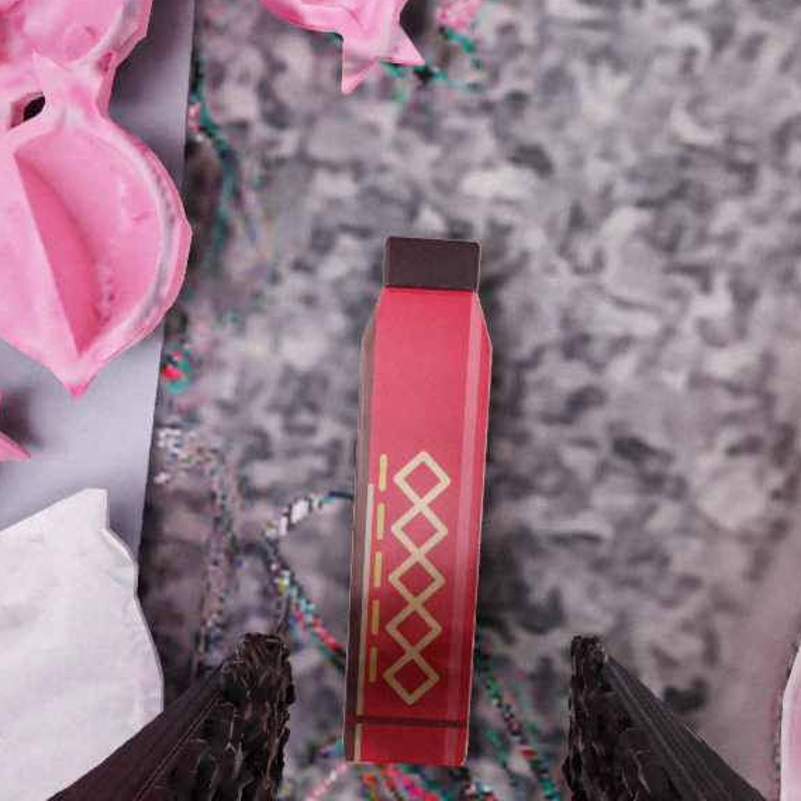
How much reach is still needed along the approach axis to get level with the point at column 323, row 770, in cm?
0.7cm
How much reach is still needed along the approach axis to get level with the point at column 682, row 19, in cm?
4.4cm
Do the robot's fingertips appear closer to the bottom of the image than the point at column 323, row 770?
no
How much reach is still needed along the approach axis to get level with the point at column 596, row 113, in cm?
3.9cm
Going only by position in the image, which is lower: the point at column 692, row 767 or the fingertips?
the point at column 692, row 767
